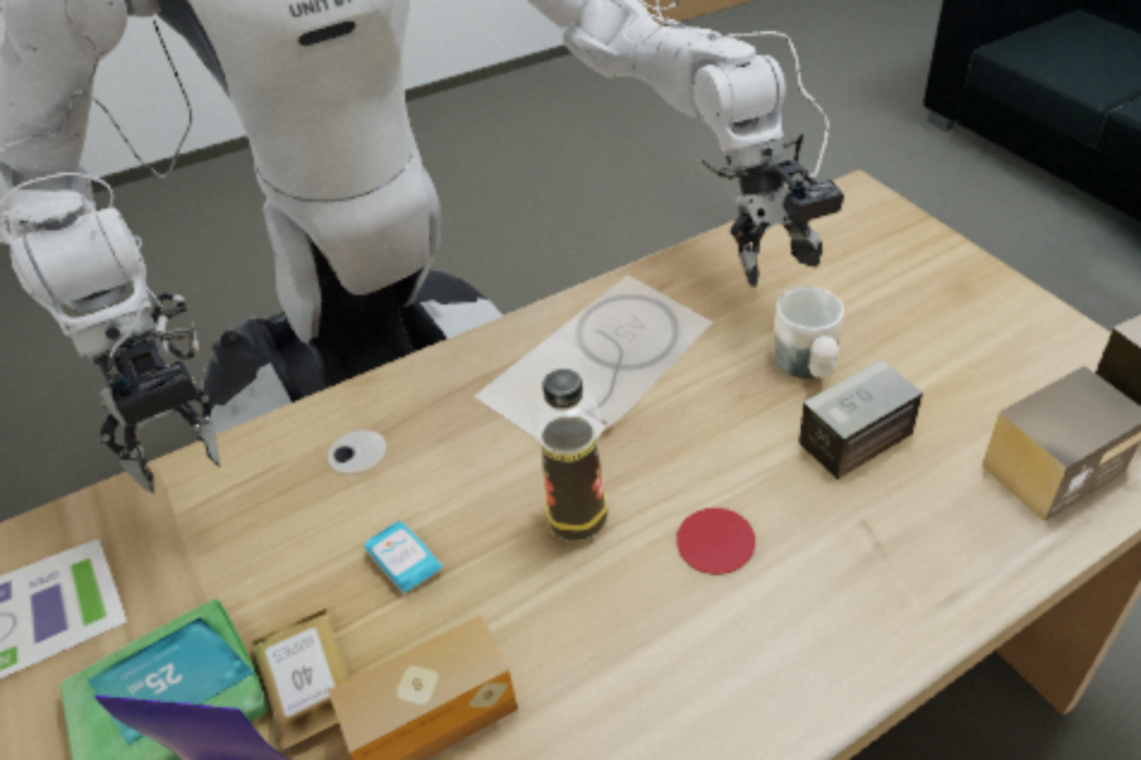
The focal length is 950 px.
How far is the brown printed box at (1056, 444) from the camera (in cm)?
110.6
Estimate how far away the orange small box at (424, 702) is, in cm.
92.3
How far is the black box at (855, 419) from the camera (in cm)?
118.6
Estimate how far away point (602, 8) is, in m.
1.379
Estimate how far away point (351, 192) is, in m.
1.323
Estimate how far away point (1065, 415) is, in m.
1.109
